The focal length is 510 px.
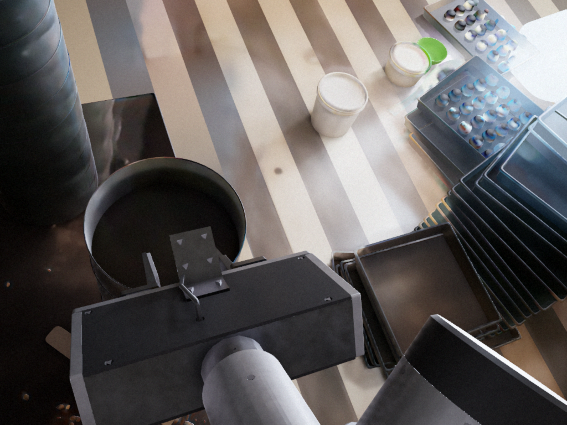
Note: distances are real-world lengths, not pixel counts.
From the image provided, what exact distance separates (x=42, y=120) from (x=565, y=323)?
1.807m

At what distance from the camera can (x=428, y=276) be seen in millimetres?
1535

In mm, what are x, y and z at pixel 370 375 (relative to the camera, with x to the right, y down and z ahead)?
(269, 502, 1584)

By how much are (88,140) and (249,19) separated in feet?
5.280

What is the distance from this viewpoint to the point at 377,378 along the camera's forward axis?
5.198 ft

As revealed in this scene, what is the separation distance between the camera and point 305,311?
11.35 inches

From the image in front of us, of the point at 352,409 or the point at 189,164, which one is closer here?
the point at 189,164

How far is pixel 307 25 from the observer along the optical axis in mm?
2244

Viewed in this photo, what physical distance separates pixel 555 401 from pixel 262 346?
0.175 meters

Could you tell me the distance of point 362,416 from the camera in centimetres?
16.4

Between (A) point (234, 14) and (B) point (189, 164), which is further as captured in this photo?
(A) point (234, 14)

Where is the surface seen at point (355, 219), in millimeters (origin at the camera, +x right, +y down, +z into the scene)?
(255, 25, 1833)

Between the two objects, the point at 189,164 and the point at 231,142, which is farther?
the point at 231,142

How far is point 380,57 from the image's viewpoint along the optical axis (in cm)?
223.6

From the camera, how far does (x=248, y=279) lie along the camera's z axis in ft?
1.087

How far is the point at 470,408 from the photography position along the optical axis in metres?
0.135

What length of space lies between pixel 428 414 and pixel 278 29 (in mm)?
2223

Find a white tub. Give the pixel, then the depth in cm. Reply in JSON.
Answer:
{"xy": [336, 93], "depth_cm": 186.6}
